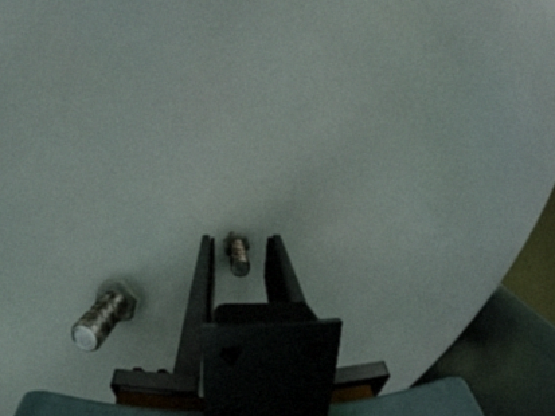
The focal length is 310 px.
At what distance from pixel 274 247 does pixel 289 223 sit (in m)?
0.06

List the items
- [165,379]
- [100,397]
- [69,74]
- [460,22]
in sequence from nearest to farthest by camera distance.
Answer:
[165,379]
[69,74]
[100,397]
[460,22]

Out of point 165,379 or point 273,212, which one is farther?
point 273,212

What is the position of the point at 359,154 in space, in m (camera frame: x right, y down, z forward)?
(0.060, -0.038, 0.216)

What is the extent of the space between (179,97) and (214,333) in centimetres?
17.8

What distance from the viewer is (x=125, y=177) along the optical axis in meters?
0.19

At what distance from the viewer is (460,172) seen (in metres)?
0.23

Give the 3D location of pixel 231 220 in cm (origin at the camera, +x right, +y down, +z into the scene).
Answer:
(-3.1, 0.9, 20.4)

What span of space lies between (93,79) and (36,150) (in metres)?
0.07

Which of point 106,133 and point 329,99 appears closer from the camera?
point 106,133

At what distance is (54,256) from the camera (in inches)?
7.21

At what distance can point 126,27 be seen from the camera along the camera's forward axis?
0.18 m

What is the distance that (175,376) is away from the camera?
78 millimetres

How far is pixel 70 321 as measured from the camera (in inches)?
7.44

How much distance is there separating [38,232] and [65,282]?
0.04 meters

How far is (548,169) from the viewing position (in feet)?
0.86

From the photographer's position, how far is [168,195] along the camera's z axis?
0.20 metres

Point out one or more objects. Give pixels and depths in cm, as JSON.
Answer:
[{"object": "large silver bolt", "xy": [85, 330], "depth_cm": 13.0}, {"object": "dark grey metal bolt", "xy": [235, 247], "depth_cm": 17.2}]
